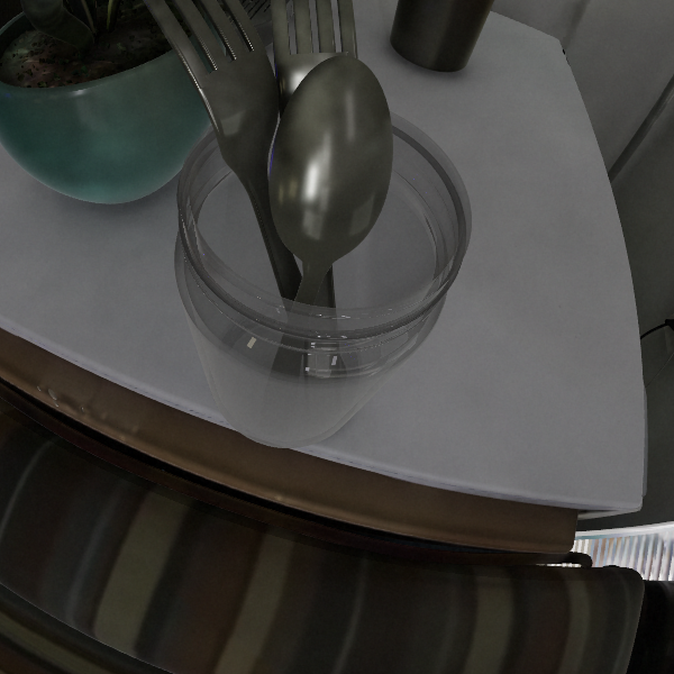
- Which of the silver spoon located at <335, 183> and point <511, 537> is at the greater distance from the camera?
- My answer is point <511, 537>.
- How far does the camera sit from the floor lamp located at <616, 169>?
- About 493 mm.
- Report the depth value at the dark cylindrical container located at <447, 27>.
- The camera is 300 mm from the dark cylindrical container located at <447, 27>.
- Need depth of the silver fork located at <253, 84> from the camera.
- It's about 86 mm away.
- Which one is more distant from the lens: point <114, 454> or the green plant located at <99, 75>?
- Point <114, 454> is further.
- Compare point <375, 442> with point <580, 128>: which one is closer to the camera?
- Point <375, 442> is nearer.
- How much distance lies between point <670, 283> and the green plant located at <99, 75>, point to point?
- About 893 mm, straight-line.
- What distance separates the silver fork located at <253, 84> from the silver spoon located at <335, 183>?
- They're about 31 mm apart.
